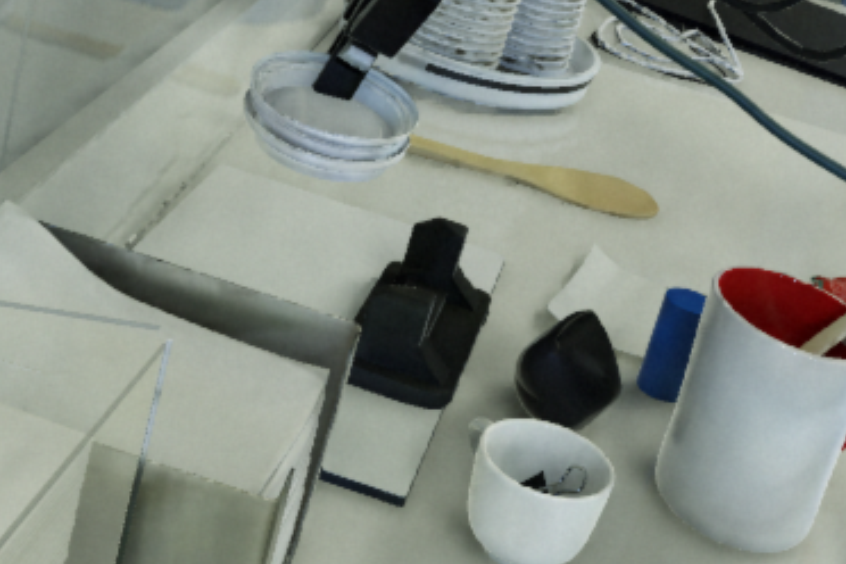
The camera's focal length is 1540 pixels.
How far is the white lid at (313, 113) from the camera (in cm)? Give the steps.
True span ≈ 9.5 cm
Opposite edges: (246, 91), (408, 145)
Apparent span = √((408 − 246)² + (145 − 91)²) = 171 px
Depth = focal length × true span ÷ apparent span = 1540 × 9.5 ÷ 171 = 85.6 cm
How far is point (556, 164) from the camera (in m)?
1.20
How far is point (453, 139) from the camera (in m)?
1.19
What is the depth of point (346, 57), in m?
0.84
